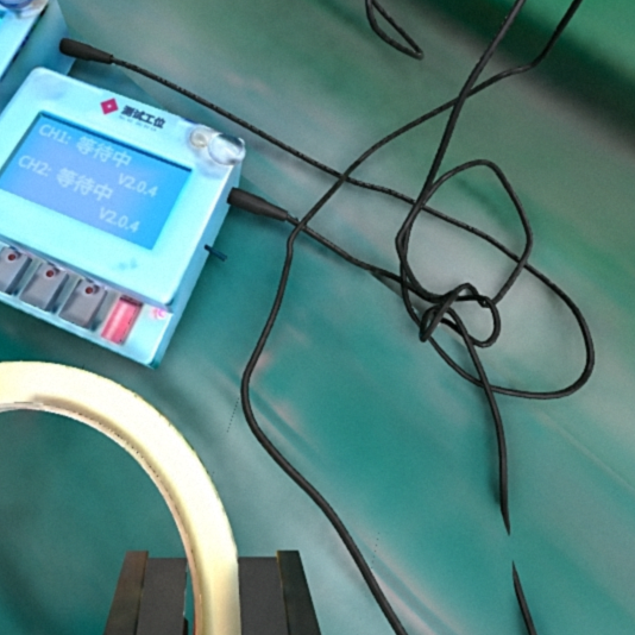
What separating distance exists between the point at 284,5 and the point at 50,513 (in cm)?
31.3

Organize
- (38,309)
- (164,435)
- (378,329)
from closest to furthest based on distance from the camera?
1. (164,435)
2. (38,309)
3. (378,329)

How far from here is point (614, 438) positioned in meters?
0.258

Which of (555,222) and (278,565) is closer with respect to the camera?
(278,565)

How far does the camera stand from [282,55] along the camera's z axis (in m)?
0.257

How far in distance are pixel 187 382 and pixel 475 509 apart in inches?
5.02

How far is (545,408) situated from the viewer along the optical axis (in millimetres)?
253

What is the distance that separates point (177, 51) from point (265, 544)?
10.44 inches

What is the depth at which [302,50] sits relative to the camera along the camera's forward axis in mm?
261

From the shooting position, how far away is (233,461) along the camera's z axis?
0.195 m

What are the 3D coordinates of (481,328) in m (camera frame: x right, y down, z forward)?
(0.075, 0.001, 0.253)

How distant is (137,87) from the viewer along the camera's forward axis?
212 millimetres

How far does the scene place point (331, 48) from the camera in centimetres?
26.6

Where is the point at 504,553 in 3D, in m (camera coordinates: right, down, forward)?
(0.065, 0.087, 0.218)

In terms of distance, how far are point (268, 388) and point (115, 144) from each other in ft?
0.409

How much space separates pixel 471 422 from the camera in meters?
0.225

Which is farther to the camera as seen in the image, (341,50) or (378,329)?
(341,50)
